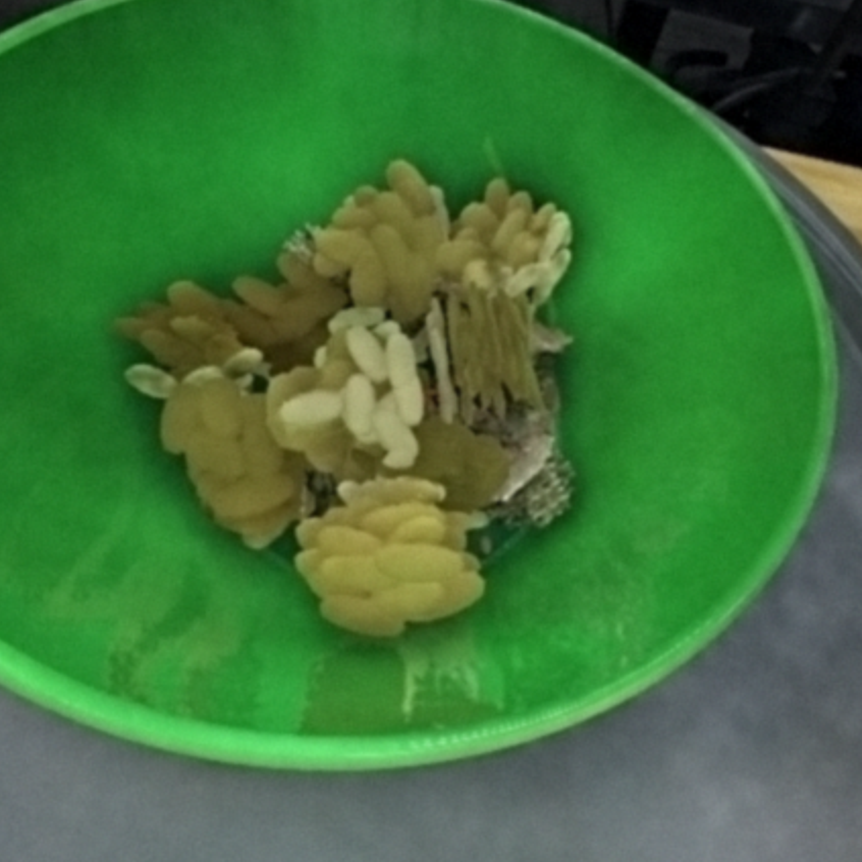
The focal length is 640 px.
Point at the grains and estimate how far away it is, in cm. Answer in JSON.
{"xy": [410, 555], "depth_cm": 10.7}
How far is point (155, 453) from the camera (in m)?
0.136
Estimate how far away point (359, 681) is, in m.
0.097
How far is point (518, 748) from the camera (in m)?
0.134
